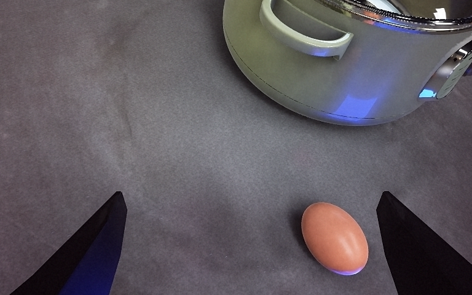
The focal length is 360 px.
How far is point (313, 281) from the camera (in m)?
0.286
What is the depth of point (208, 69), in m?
0.392
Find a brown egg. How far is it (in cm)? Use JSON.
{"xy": [334, 233], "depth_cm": 26.6}
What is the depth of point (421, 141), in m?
0.386
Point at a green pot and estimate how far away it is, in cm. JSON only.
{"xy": [308, 52], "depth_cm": 25.8}
